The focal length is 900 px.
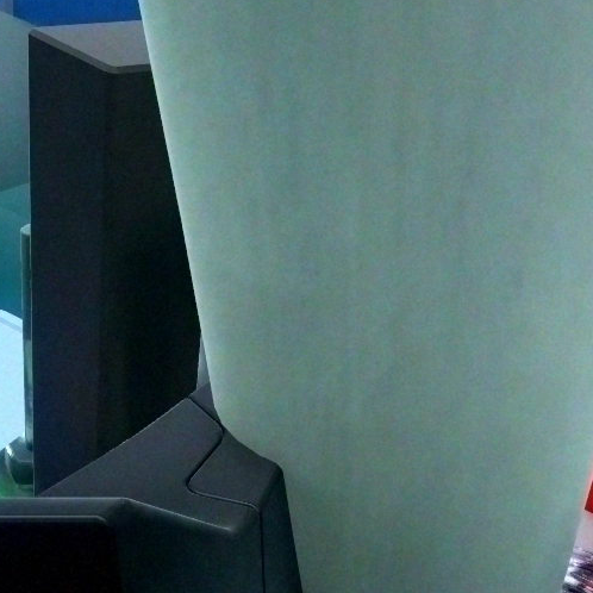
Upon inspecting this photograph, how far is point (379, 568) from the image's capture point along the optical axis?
6.8cm

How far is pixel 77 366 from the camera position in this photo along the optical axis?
0.520ft

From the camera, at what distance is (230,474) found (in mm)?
63

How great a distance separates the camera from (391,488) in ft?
0.198

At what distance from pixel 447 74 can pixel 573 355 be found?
23 mm

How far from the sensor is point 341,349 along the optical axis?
0.052 meters

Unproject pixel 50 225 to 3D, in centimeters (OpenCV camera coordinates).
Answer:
(-3.9, -1.2, 15.1)

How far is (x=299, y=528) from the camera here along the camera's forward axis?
6.9 centimetres

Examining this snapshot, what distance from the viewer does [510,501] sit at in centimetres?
6.3

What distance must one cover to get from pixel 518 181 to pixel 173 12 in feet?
0.059

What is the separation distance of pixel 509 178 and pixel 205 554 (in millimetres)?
24

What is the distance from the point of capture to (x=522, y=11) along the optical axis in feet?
0.112

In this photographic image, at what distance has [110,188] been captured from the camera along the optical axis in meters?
0.137

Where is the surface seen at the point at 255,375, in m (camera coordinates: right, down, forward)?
(-0.002, 0.005, 0.059)

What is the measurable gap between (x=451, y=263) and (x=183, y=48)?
0.017 meters

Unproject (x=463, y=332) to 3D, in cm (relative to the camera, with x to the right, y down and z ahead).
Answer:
(0.9, 0.2, 4.9)
